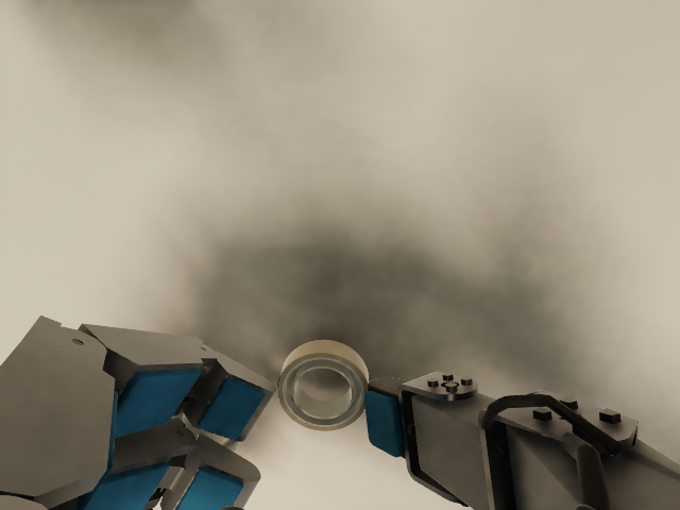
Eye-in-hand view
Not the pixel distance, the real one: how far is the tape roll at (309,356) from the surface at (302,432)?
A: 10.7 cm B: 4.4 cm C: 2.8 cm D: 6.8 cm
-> D
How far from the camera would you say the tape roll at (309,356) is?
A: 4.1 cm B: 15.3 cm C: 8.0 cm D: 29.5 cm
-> B
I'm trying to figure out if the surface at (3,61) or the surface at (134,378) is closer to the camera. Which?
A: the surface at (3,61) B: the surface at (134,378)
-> B
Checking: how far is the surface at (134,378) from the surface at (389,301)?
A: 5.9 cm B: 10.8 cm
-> B
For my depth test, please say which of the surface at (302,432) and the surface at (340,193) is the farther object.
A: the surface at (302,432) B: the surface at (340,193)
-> A
